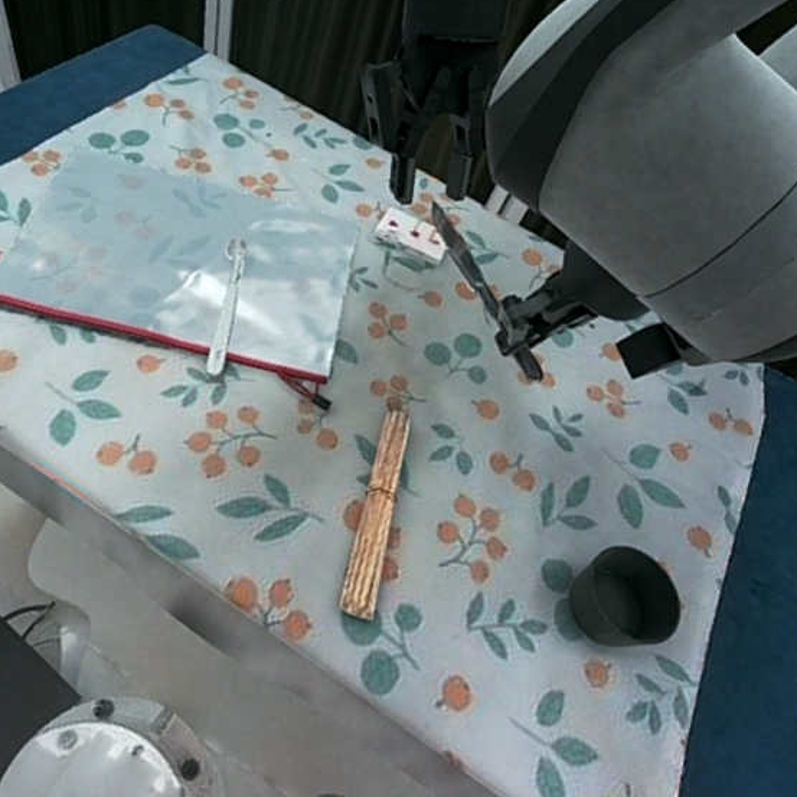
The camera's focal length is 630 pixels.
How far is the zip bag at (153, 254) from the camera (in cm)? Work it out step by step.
Actual size ≈ 33.7 cm
Opposite edges: (30, 214), (341, 316)
Size in the image = √((341 - 30)² + (316 - 214)²) = 327 px
Distance = focal length × actual size / size in the image = 630 × 33.7 / 327 = 64.9 cm
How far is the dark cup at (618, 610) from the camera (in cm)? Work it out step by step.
Actual size ≈ 8.5 cm
Opposite edges: (590, 639), (662, 567)
Size in the image = √((662 - 590)² + (639 - 567)²) = 102 px
Distance = focal length × actual size / size in the image = 630 × 8.5 / 102 = 52.5 cm
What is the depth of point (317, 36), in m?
0.99
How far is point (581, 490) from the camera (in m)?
0.61
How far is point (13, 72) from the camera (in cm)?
129.2
